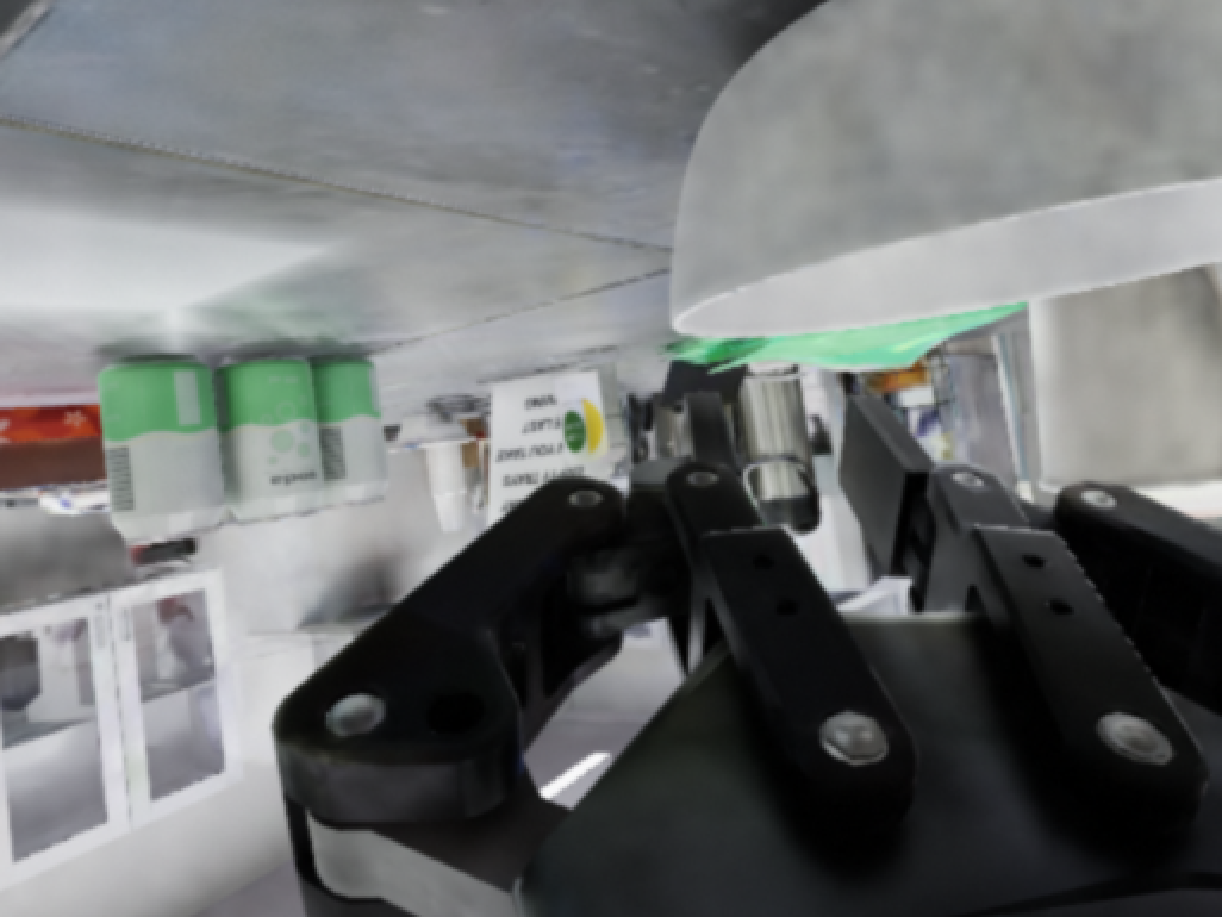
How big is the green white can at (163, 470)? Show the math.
Physical size ≈ 12.1 cm
Opposite edges: (151, 355), (171, 540)
Size in pixels = sqrt((171 - 151)^2 + (540 - 355)^2) = 186 px
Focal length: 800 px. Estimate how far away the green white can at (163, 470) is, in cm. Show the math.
Distance = focal length * physical size / size in pixels = 800 * 12.1 / 186 = 52.0 cm
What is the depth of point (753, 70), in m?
0.173
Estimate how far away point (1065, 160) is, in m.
0.126
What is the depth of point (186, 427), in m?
0.523
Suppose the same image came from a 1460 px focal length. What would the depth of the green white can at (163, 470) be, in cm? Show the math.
Distance = focal length * physical size / size in pixels = 1460 * 12.1 / 186 = 95.0 cm
